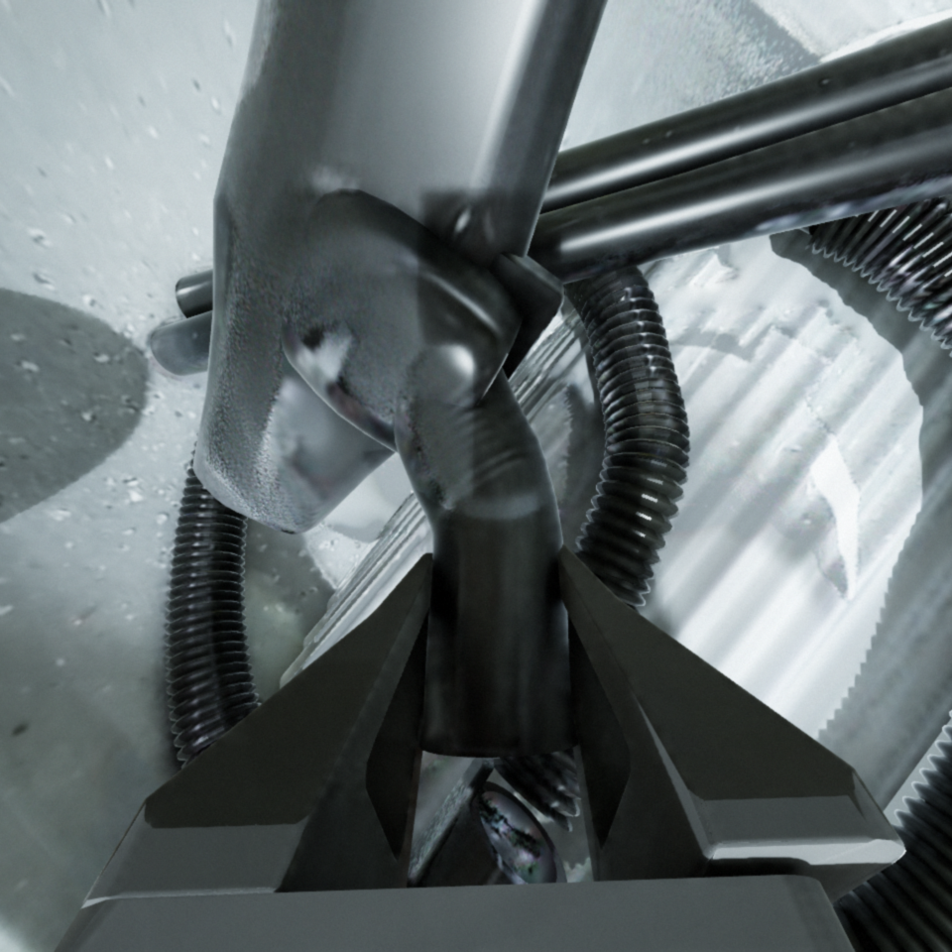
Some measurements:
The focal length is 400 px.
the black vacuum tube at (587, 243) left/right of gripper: Right
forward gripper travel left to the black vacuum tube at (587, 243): 12.2cm
